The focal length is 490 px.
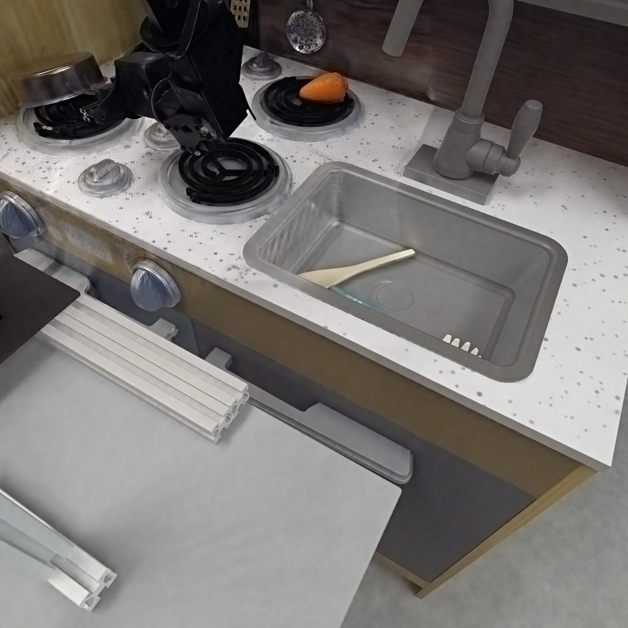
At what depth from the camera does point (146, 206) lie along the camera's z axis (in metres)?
0.480

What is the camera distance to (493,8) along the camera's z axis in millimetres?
396

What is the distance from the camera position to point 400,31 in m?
0.421

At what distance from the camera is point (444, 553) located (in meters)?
0.615

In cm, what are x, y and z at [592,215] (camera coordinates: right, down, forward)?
(28.7, -10.1, 50.4)

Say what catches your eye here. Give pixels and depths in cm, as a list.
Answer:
- stove knob [267,62]: 65.1 cm
- orange toy food [335,85]: 55.4 cm
- panel knob [154,295]: 49.4 cm
- tap lever [517,142]: 46.0 cm
- metal pot [68,69]: 49.5 cm
- tap spout [480,85]: 44.3 cm

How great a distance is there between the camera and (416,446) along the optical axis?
464mm

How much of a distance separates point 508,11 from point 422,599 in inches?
32.81

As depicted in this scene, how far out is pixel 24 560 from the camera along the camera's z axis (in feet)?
0.749

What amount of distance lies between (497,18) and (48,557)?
0.490 meters

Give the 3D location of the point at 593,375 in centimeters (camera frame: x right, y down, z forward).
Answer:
(21.8, 4.8, 38.2)

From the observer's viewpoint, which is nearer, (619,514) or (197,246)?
(197,246)

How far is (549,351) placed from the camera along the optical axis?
395mm

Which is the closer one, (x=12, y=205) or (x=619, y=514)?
(x=12, y=205)

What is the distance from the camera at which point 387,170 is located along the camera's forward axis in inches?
21.05

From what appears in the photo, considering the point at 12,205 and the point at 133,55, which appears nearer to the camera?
the point at 133,55

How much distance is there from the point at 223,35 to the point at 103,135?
253 millimetres

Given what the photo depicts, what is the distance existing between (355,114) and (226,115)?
0.254 meters
